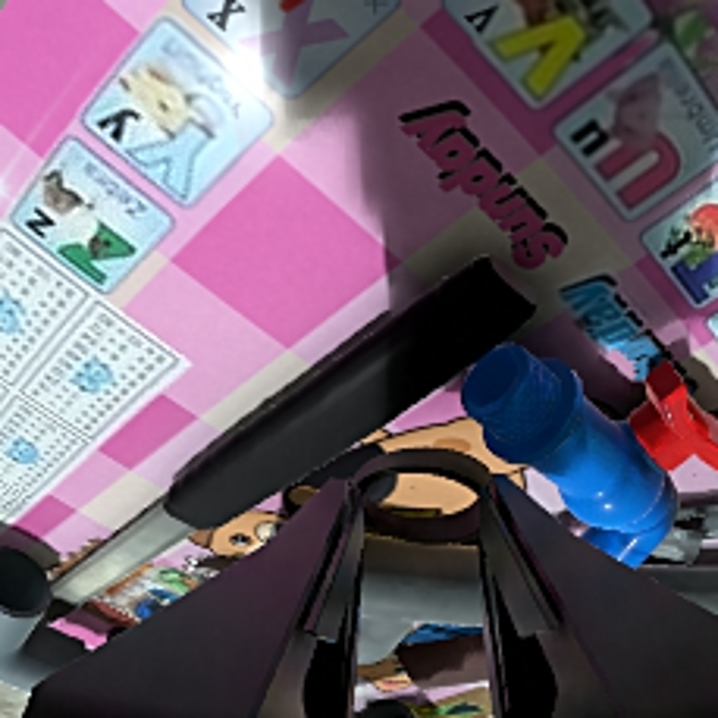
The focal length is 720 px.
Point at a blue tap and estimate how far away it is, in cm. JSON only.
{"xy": [587, 453], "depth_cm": 15.9}
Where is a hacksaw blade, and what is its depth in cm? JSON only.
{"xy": [230, 490], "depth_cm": 18.6}
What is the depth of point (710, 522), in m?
0.209
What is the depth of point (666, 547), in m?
0.208
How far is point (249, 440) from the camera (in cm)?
17.6
